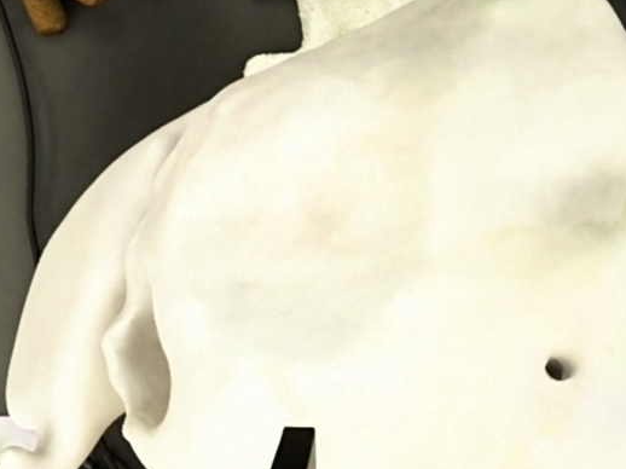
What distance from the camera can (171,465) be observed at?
0.30 metres

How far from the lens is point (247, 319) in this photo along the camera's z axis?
0.29 m

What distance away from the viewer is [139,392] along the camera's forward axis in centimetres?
38.2

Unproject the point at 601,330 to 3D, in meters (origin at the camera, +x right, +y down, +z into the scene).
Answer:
(0.101, 0.033, 0.233)

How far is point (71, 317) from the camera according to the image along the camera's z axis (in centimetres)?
42.8

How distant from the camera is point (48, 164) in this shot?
58.5cm

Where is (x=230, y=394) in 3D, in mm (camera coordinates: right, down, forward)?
(-34, 63, 277)

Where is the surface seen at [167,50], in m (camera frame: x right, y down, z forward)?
(-0.122, -0.153, 0.567)

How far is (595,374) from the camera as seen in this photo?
24.0 cm

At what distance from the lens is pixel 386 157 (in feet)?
0.87

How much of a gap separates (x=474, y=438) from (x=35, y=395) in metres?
0.34

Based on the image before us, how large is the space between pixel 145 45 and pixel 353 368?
40.5 cm

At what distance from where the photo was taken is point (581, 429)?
0.24 m

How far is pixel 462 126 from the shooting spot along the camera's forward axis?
0.24 meters
